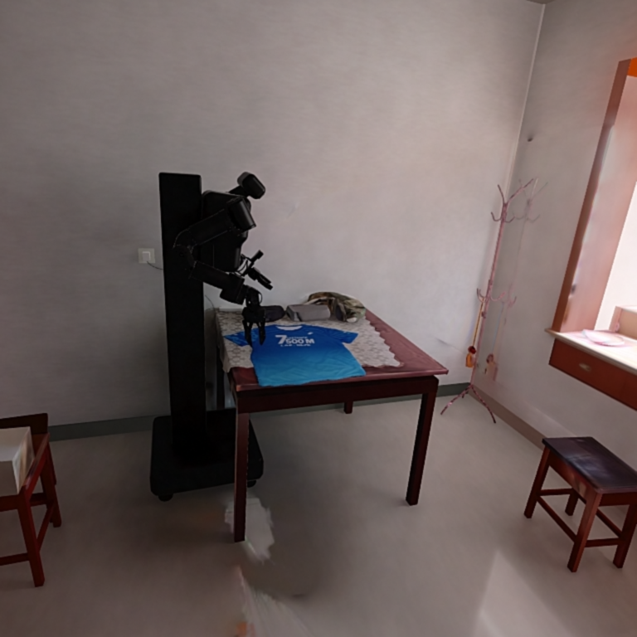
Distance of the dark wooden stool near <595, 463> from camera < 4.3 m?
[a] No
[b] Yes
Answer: b
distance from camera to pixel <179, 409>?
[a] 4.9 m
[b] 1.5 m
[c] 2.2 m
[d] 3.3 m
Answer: c
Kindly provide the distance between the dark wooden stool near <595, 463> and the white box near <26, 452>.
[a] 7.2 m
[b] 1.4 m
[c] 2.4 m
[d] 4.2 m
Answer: c
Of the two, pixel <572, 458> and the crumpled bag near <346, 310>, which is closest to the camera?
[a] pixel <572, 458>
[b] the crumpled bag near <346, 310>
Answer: a
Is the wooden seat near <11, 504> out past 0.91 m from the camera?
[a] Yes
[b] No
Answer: a
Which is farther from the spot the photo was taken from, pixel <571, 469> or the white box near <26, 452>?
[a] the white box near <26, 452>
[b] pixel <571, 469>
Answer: b
